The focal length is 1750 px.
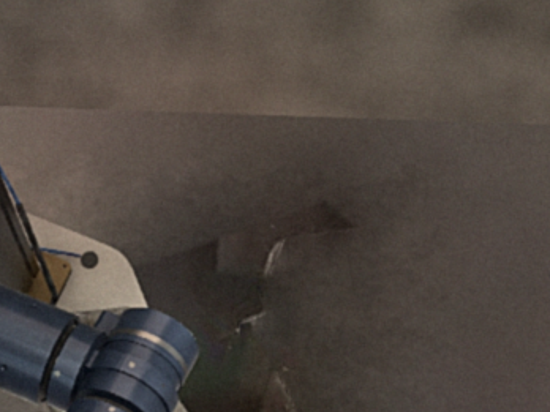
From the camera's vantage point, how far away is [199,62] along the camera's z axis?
3.309 metres

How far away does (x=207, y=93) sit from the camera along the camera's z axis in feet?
10.781

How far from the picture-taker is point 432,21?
3.334m

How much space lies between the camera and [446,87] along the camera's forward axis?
3286 millimetres

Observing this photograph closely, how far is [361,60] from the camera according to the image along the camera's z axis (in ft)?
10.850

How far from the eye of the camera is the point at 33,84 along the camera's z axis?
129.79 inches

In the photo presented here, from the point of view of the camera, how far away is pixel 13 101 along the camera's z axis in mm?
3284
